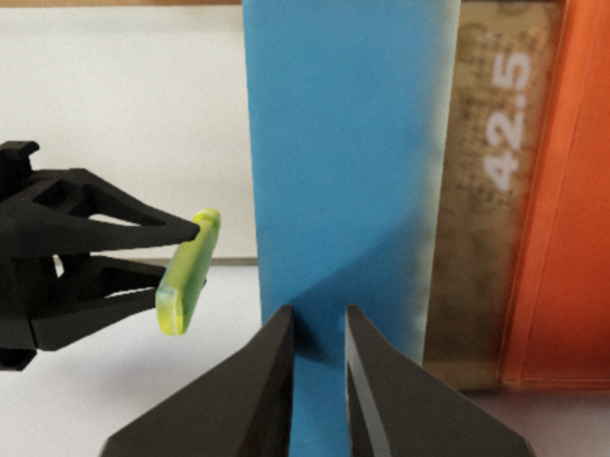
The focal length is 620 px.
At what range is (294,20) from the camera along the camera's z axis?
121 mm

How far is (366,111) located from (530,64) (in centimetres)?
30.3

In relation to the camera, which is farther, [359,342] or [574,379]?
[574,379]

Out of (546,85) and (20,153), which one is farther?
(546,85)

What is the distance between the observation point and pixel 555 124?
1.285 feet

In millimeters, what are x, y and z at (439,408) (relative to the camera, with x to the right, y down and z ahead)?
(20, 27, 90)

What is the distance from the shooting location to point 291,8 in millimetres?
120

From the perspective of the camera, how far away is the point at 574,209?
16.70 inches

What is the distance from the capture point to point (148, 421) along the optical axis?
87 mm

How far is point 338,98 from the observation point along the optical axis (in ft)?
0.42

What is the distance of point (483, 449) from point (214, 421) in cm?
3.7

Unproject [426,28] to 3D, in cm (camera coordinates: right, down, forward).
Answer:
(2.4, -3.9, 12.1)

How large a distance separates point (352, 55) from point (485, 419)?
0.243ft

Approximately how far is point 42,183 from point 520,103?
0.958ft

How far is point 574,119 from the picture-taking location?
39.0cm

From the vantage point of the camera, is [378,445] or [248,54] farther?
[248,54]

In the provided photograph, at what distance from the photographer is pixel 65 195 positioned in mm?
308
